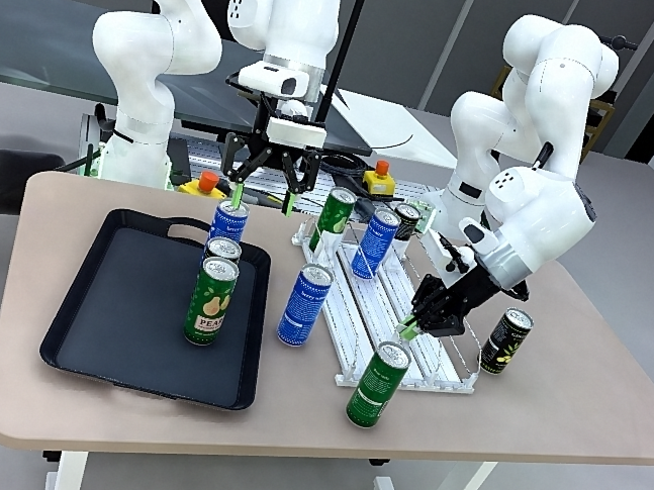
| lens-to-black soda can seen at (493, 364) distance | 46.9in |
| the spot at (217, 119) vs the blue water can seen at (304, 292) closest | the blue water can seen at (304, 292) |
| depth at the spot at (364, 218) | 68.9in |
